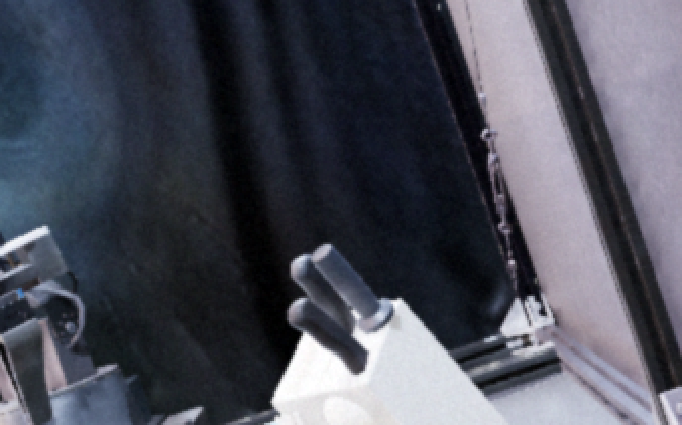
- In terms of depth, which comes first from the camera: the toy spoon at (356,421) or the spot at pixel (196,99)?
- The toy spoon at (356,421).
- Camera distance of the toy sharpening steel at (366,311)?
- 79.3 cm.
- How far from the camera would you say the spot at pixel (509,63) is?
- 109.4 cm.
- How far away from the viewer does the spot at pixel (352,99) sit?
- 138.2 cm.
